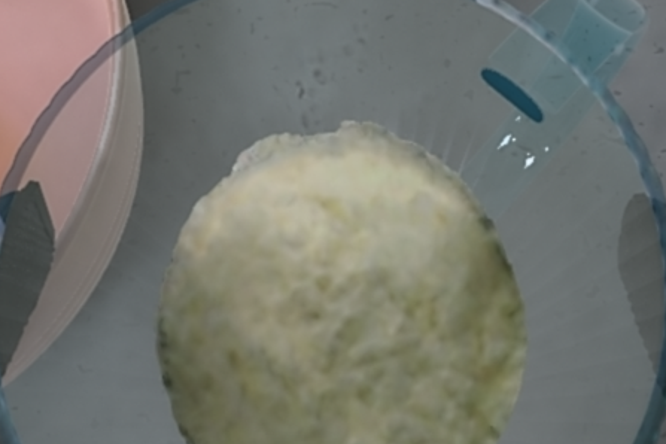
remaining end effector advance to the white powder seen at [298, 264], in inches?
Answer: ~0.9 inches
Lateral offset, tool tip to the white powder seen at [298, 264], in inches?
Answer: Left by 0.3 inches
